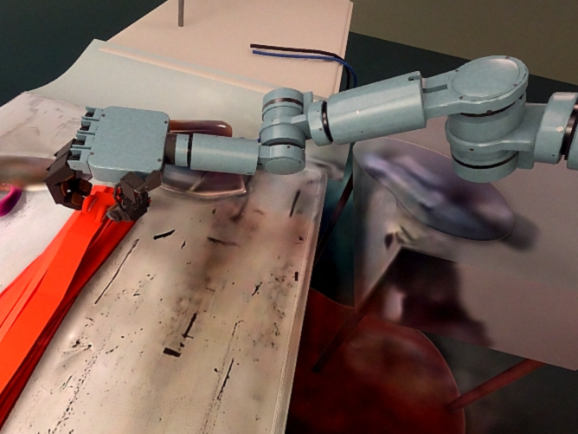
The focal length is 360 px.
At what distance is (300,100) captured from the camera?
0.51 m

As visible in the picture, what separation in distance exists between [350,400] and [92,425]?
2.758 feet

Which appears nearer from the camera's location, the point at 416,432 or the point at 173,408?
the point at 173,408

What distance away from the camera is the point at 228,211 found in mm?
644

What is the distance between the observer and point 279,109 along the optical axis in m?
0.50

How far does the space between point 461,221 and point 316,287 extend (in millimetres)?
924

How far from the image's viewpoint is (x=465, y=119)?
0.44 m

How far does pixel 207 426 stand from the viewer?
0.40 meters

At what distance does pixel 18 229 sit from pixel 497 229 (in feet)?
2.74

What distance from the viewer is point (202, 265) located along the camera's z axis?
0.55 m

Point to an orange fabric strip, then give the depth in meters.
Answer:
(42, 306), 0.408 meters

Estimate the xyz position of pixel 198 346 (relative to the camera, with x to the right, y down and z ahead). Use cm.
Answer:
(-12.0, 17.0, 46.1)

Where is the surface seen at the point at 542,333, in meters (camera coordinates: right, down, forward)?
(0.491, 0.231, 0.796)

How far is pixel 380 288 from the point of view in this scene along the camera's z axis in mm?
759

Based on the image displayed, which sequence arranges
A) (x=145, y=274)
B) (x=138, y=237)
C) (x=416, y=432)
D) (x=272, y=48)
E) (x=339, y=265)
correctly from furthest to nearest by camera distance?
(x=339, y=265) > (x=272, y=48) > (x=416, y=432) > (x=138, y=237) > (x=145, y=274)

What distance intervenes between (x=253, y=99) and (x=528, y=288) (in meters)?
0.74

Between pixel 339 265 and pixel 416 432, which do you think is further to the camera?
pixel 339 265

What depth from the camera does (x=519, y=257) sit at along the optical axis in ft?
2.39
